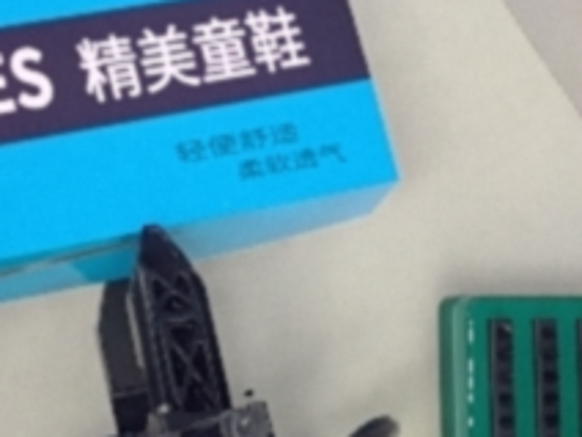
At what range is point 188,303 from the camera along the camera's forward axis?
483mm

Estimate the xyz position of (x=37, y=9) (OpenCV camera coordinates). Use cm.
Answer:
(-9.5, -7.8, 49.4)

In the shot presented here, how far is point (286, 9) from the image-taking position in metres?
0.530

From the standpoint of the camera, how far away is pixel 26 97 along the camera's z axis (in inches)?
19.23

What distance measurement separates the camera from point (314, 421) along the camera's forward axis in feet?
2.074

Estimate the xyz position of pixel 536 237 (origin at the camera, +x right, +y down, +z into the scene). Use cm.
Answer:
(12.3, 0.9, 68.5)

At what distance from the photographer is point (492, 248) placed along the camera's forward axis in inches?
26.56

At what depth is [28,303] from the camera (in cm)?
58.4

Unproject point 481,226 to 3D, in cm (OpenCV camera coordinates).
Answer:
(9.4, 0.4, 67.3)

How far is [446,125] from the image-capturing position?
26.36 inches

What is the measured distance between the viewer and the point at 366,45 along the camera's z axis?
2.152 ft

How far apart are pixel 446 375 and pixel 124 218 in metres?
0.216

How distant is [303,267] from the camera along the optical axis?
25.01 inches
